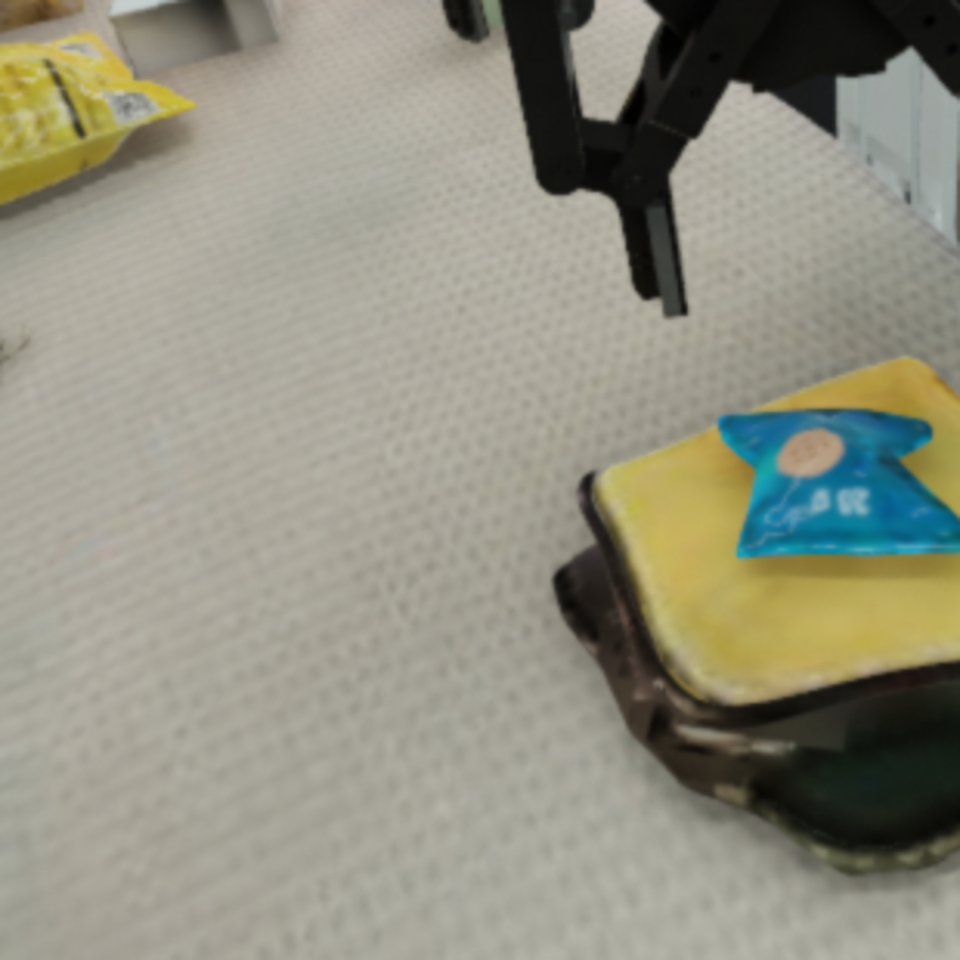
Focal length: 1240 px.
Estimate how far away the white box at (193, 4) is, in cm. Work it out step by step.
Actual size ≈ 10.1 cm
Edges: (112, 4), (281, 4)
Size in the image = 281 − 112 = 169 px
Distance = focal length × actual size / size in the image = 1240 × 10.1 / 169 = 74.1 cm
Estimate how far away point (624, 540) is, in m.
0.406
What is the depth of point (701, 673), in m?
0.356
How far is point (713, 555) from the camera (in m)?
0.390
